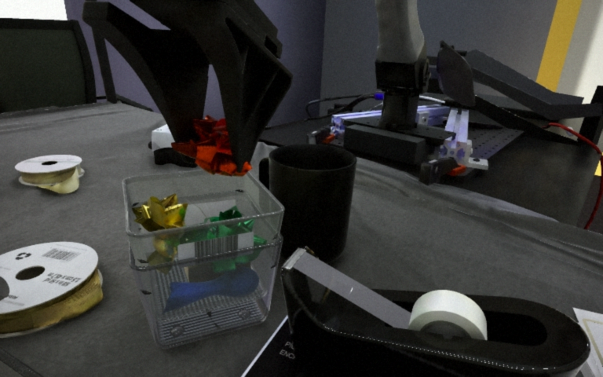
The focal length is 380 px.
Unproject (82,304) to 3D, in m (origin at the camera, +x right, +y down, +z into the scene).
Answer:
(-0.171, 0.091, 0.300)

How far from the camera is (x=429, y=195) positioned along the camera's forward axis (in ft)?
1.77

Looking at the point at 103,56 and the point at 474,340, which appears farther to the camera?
the point at 103,56

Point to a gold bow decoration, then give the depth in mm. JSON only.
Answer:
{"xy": [152, 214], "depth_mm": 268}

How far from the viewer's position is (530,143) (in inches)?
33.96

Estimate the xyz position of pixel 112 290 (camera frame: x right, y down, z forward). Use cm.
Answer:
(-16.3, 8.8, 33.1)

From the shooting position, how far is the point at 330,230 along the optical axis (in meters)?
0.35

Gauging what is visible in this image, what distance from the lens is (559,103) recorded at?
2.949 ft

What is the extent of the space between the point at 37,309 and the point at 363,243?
11.85 inches

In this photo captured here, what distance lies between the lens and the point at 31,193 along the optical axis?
1.629ft

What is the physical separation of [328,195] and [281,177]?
45mm

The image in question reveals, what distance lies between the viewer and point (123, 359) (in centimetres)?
26.6

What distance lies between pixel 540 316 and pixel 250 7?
0.23 m

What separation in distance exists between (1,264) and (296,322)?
269 millimetres

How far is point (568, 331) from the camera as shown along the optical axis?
190mm

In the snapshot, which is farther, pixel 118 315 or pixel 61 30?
pixel 61 30

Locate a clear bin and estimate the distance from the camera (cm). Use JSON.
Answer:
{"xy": [221, 294], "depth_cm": 26.4}

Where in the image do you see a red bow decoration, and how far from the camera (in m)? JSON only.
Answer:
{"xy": [210, 148], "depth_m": 0.268}

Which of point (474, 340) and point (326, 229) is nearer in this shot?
point (474, 340)

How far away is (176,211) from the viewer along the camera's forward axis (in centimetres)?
26.8

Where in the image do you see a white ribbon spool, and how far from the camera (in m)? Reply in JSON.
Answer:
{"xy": [54, 171], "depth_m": 0.529}
